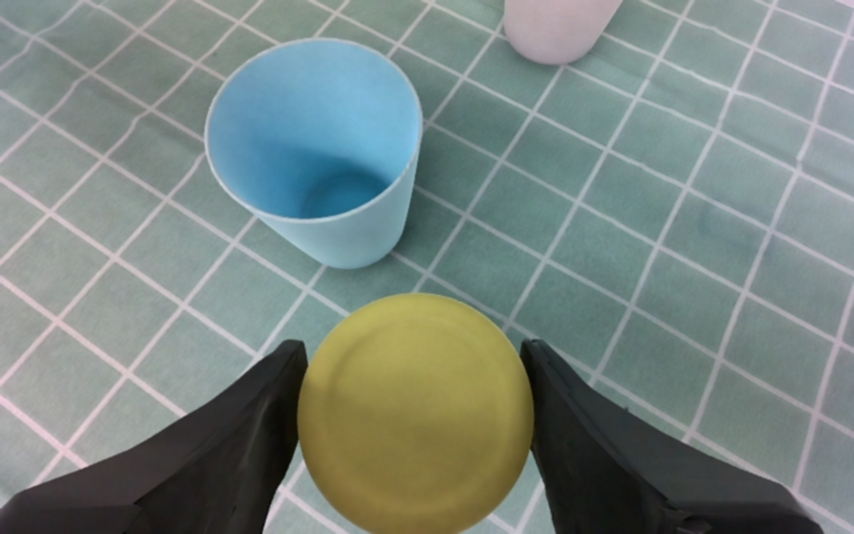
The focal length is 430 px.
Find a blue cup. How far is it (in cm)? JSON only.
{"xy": [270, 132], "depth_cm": 18.5}
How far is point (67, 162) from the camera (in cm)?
23.9
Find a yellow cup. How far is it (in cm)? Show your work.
Position in the image: (404, 396)
Edges: (298, 413), (533, 413)
Size in pixels = 533 - 298 = 235 px
Actual size ~ 5.5 cm
Distance from the camera = focal length * actual size / size in pixels = 430 * 5.5 / 235 = 10.1 cm
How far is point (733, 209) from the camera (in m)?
0.230
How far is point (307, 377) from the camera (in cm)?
10.3
